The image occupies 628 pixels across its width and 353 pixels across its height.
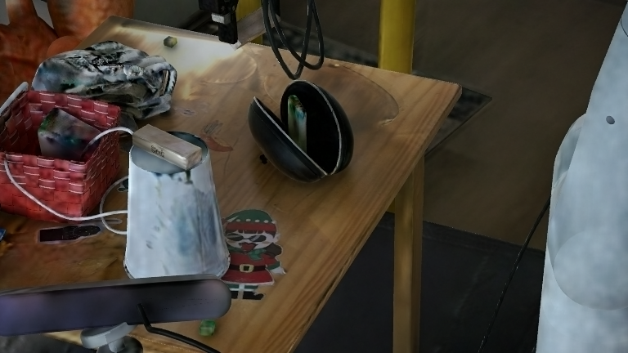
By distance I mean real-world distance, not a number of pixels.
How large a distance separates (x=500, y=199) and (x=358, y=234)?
1752 millimetres

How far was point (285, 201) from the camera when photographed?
190.6 centimetres

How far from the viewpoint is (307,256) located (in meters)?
1.82

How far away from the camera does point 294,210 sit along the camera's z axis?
1.89m

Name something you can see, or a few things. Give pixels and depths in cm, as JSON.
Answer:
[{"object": "black case", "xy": [275, 140], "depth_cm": 191.8}, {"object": "white cable", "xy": [38, 202], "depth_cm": 181.8}, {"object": "wooden block", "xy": [145, 136], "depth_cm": 173.0}]

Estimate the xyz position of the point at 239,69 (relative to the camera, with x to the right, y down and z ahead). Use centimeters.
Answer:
(-9.6, -13.8, 215.7)

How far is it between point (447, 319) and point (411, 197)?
48.3 centimetres

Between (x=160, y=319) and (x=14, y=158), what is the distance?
67.3 cm

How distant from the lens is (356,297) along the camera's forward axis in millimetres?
2623

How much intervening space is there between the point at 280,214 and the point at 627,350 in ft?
1.43

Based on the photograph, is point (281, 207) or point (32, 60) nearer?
point (281, 207)

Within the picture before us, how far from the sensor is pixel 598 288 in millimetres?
1515

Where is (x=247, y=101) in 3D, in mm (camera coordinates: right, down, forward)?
(-83, -93, 2089)

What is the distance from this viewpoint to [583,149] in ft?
5.05

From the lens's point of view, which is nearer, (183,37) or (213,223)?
(213,223)

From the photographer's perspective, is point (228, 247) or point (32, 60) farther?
point (32, 60)

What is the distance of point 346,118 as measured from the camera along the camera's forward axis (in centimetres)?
193.7

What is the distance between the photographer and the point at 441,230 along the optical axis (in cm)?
277.3
